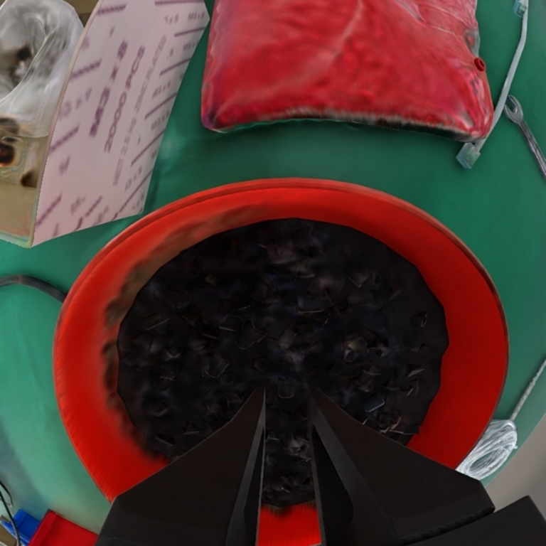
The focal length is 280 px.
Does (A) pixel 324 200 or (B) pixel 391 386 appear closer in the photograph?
(A) pixel 324 200

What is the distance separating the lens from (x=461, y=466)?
17.6cm

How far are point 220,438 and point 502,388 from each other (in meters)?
0.09

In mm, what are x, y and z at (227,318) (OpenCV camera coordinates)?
(-17, 17, 104)

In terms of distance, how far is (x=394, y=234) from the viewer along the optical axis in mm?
85

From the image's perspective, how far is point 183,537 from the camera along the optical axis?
0.97 inches

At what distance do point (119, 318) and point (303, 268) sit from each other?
0.07 m

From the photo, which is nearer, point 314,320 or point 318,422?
point 318,422

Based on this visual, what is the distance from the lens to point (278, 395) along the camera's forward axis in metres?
0.11

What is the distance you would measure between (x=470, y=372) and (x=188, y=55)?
0.20m

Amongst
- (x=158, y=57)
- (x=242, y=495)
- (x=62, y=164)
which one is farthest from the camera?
(x=158, y=57)

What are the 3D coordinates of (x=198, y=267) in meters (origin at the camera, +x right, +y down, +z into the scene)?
(-0.023, -0.002, 0.086)

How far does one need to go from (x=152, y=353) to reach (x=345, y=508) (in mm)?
86

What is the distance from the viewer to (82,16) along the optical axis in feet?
0.32

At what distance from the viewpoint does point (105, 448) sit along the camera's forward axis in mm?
87

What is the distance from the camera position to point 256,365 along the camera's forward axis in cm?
10.8

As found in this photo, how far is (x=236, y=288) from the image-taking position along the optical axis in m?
0.10
